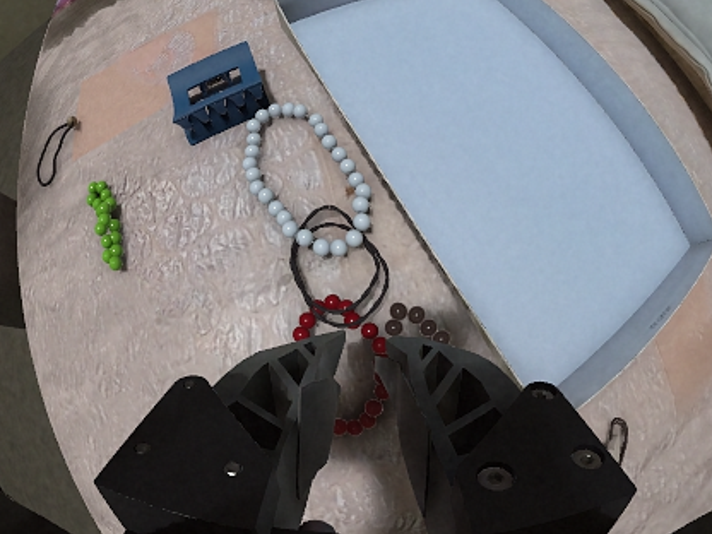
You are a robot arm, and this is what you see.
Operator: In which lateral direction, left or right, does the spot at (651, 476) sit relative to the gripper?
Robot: For the spot at (651, 476), it's right.
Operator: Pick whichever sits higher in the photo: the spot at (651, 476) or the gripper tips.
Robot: The gripper tips are higher in the photo.
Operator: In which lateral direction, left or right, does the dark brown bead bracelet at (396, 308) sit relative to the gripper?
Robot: For the dark brown bead bracelet at (396, 308), it's right.
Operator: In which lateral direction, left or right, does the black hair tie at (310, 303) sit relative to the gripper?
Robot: For the black hair tie at (310, 303), it's left.
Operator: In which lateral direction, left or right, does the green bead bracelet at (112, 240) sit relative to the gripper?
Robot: For the green bead bracelet at (112, 240), it's left.
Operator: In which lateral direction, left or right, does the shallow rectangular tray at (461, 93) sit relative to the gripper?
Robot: For the shallow rectangular tray at (461, 93), it's right.
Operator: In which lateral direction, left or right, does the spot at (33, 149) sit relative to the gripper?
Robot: For the spot at (33, 149), it's left.
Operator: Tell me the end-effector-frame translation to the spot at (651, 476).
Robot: In the end effector's own frame, reaching the spot at (651, 476) takes a move of 0.208 m right, 0.140 m down and 0.009 m forward.
